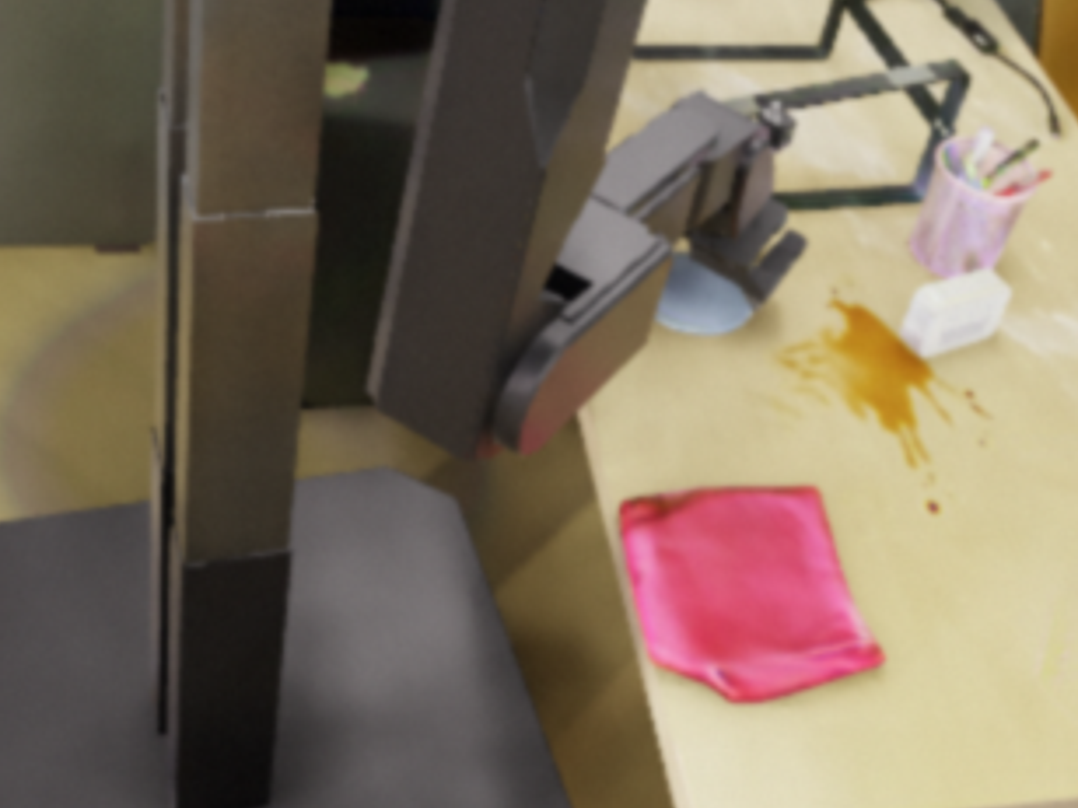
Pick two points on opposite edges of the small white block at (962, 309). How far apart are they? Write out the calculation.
Real span ≈ 9.6 cm
Endpoints: (899, 330), (1011, 293)
Span in pixels = √((1011 - 899)² + (330 - 293)²) = 118 px
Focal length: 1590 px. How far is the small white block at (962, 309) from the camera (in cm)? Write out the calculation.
Depth = focal length × real span / span in pixels = 1590 × 9.6 / 118 = 129.4 cm
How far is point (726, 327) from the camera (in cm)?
125.4
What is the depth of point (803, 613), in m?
1.047
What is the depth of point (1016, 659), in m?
1.068
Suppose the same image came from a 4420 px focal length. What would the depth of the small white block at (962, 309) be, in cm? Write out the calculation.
Depth = focal length × real span / span in pixels = 4420 × 9.6 / 118 = 359.6 cm
